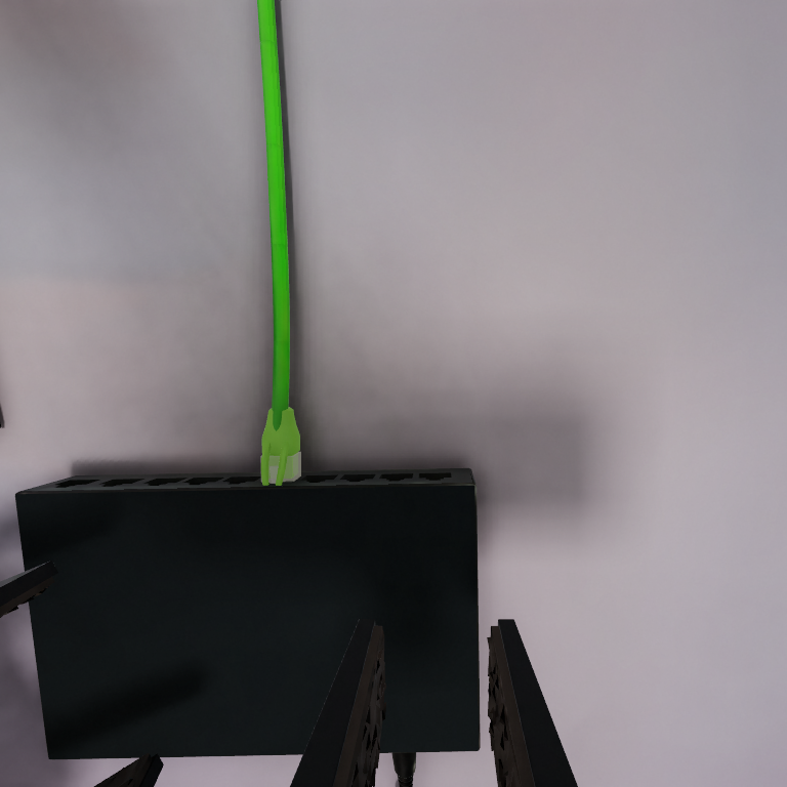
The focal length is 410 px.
the green network cable located at 280,333 lateral displacement from the gripper axis: 0.055 metres to the left
gripper-frame in-plane fingertip move to the green plug located at 282,455: 0.054 metres to the left; 0.046 metres up
pixel 329,573 lateral side relative to the gripper: left
wrist-cam end effector alignment to pixel 264,70: 0.059 metres to the left; 0.177 metres up
